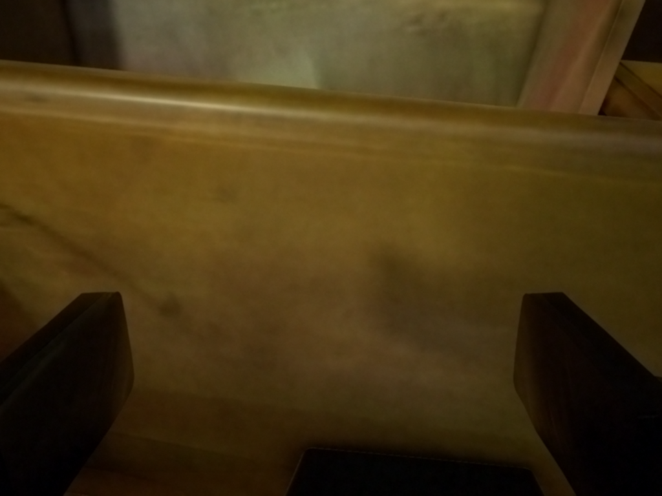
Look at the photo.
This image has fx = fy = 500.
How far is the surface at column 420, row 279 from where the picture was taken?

0.229 m

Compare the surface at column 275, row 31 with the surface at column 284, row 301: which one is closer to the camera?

The surface at column 284, row 301

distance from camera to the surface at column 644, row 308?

0.225 m

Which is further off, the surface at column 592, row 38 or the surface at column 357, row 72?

The surface at column 357, row 72

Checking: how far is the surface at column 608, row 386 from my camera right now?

0.065 m

